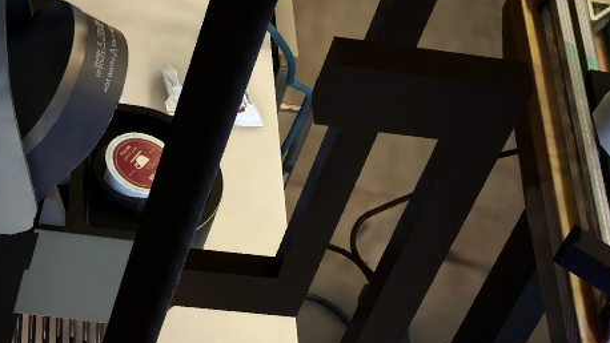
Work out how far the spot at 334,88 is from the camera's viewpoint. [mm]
436 millimeters.
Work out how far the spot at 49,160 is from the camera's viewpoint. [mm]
1052 millimeters.
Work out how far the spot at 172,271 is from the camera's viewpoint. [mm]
559 millimeters.
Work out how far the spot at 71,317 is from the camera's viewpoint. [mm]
1160 millimeters.
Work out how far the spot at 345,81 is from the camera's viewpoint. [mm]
434 millimeters.
